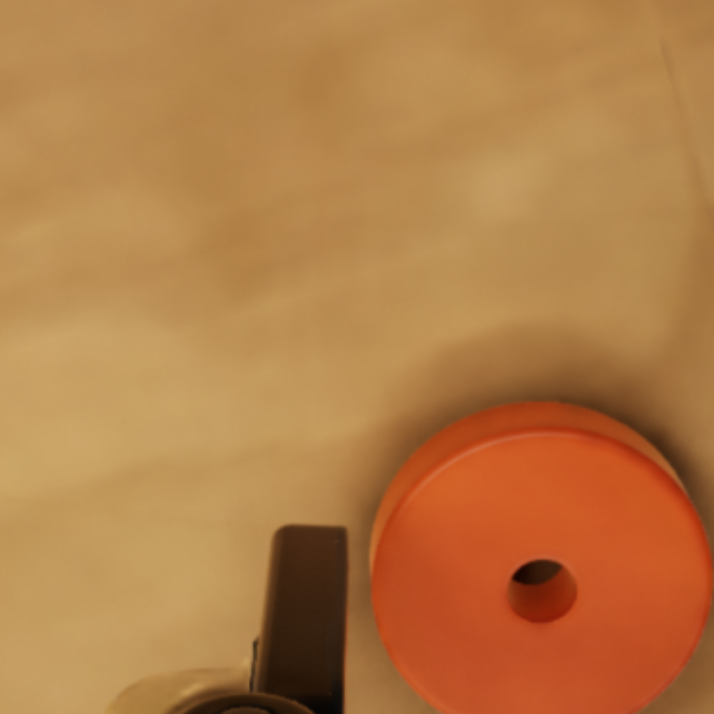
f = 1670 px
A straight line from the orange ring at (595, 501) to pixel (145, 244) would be 2.2 inches long.
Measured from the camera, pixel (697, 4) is 6.8 inches away.
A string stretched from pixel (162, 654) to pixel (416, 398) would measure 1.7 inches.
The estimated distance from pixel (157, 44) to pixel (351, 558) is 2.4 inches.
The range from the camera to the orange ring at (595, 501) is 7.0 inches.
